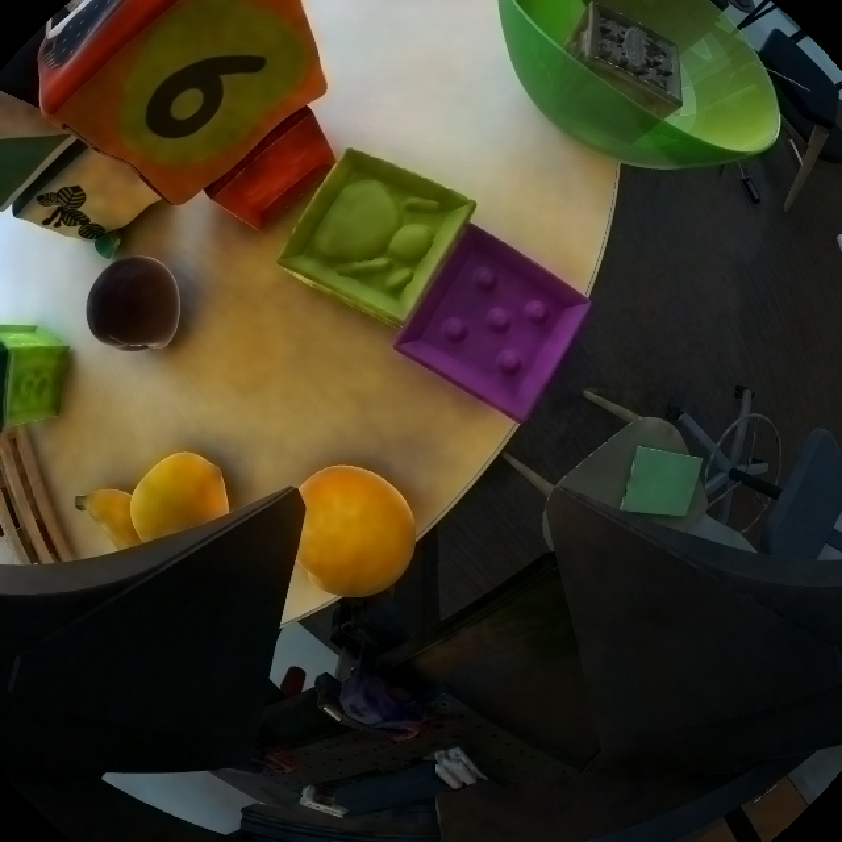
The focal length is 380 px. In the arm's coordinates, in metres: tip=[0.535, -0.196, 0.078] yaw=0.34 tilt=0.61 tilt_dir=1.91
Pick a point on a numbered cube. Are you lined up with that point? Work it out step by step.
Numbered cube: pixel (200, 55)
Spot straight below the gripper: (423, 437)
Offset right in the picture: about -0.063 m
Offset up in the picture: about 0.130 m
Picture right, in the arm's axes = (cos(yaw), sin(yaw)) = (cos(0.34), sin(0.34)) = (0.943, 0.333)
Picture up, in the arm's axes = (-sin(yaw), cos(yaw)) = (-0.333, 0.943)
Move = offset right * picture right + offset up * picture up = -0.063 * (0.943, 0.333) + 0.130 * (-0.333, 0.943) = (-0.103, 0.102) m
New position = tip + move = (0.535, -0.196) + (-0.103, 0.102) = (0.432, -0.094) m
Length of the move = sqrt((-0.103)^2 + 0.102^2) = 0.145 m
Lined up (within 0.02 m)? 0.145 >= 0.02, so no
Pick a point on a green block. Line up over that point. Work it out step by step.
Green block: pixel (28, 387)
Spot straight below the gripper: (423, 437)
Offset right in the picture: about -0.263 m
Offset up in the picture: about 0.036 m
Picture right, in the arm's axes = (cos(yaw), sin(yaw)) = (cos(0.34), sin(0.34)) = (0.943, 0.333)
Picture up, in the arm's axes = (-sin(yaw), cos(yaw)) = (-0.333, 0.943)
Move = offset right * picture right + offset up * picture up = -0.263 * (0.943, 0.333) + 0.036 * (-0.333, 0.943) = (-0.260, -0.054) m
New position = tip + move = (0.535, -0.196) + (-0.260, -0.054) = (0.275, -0.250) m
Length of the move = sqrt((-0.260)^2 + (-0.054)^2) = 0.266 m
Lined up already (within 0.02 m)? 0.266 >= 0.02, so no
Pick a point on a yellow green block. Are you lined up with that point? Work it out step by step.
Yellow green block: pixel (409, 222)
Spot straight below the gripper: (423, 437)
Offset right in the picture: about -0.006 m
Offset up in the picture: about 0.090 m
Picture right, in the arm's axes = (cos(yaw), sin(yaw)) = (cos(0.34), sin(0.34)) = (0.943, 0.333)
Picture up, in the arm's axes = (-sin(yaw), cos(yaw)) = (-0.333, 0.943)
Move = offset right * picture right + offset up * picture up = -0.006 * (0.943, 0.333) + 0.090 * (-0.333, 0.943) = (-0.036, 0.083) m
New position = tip + move = (0.535, -0.196) + (-0.036, 0.083) = (0.499, -0.113) m
Length of the move = sqrt((-0.036)^2 + 0.083^2) = 0.090 m
Lined up (within 0.02 m)? 0.090 >= 0.02, so no
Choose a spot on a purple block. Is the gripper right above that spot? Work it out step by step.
Purple block: pixel (495, 300)
Spot straight below the gripper: (423, 437)
Offset right in the picture: about 0.025 m
Offset up in the picture: about 0.061 m
Picture right, in the arm's axes = (cos(yaw), sin(yaw)) = (cos(0.34), sin(0.34)) = (0.943, 0.333)
Picture up, in the arm's axes = (-sin(yaw), cos(yaw)) = (-0.333, 0.943)
Move = offset right * picture right + offset up * picture up = 0.025 * (0.943, 0.333) + 0.061 * (-0.333, 0.943) = (0.003, 0.066) m
New position = tip + move = (0.535, -0.196) + (0.003, 0.066) = (0.538, -0.130) m
Length of the move = sqrt(0.003^2 + 0.066^2) = 0.066 m
Lined up (within 0.02 m)? 0.066 >= 0.02, so no
